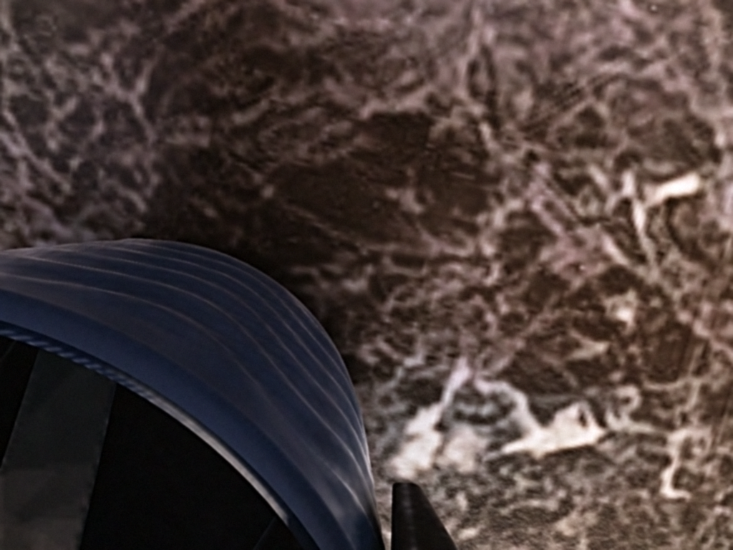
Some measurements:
Question: How far into the scene is pixel (218, 72), counting from the camera (meters)? Round it.
Answer: 0.13 m

Question: How far would I have to move to get from pixel (223, 271) to pixel (672, 478) in a straight line (meters)? Round it.
Answer: 0.11 m

Question: distance camera pixel (457, 394)
Measure in meters. Round it.
Answer: 0.14 m

